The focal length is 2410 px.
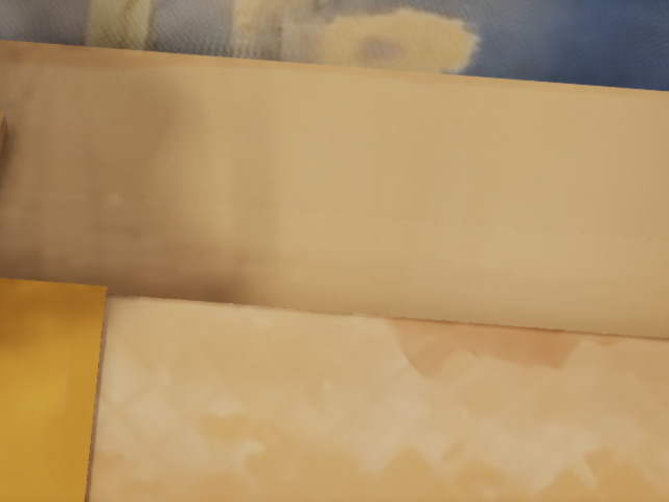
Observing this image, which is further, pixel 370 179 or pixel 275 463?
pixel 370 179

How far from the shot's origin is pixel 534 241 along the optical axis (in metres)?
1.291

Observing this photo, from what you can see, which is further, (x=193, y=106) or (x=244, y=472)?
(x=193, y=106)

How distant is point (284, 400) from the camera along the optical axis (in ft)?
4.017

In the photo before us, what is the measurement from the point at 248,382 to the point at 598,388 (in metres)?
0.178

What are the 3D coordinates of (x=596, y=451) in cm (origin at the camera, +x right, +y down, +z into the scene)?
(13.2, 10.1, 121.9)

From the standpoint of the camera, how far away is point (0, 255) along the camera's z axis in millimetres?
1288

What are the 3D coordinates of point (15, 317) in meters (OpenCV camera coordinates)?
(-0.163, 0.034, 1.230)

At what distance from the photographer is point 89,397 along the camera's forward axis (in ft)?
4.007

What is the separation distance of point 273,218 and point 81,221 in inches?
4.06

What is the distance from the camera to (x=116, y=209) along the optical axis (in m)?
1.294

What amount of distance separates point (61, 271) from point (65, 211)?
0.033 meters

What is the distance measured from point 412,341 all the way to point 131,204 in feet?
0.580

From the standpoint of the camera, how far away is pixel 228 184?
129.7cm

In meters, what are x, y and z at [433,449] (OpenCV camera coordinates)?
(0.050, 0.100, 1.219)

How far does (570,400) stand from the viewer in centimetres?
122.5

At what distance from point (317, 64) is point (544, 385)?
8.78 inches

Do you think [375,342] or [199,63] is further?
[199,63]

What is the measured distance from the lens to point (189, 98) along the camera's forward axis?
4.291 feet

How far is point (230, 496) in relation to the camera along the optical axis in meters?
1.213

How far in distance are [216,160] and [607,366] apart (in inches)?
9.46
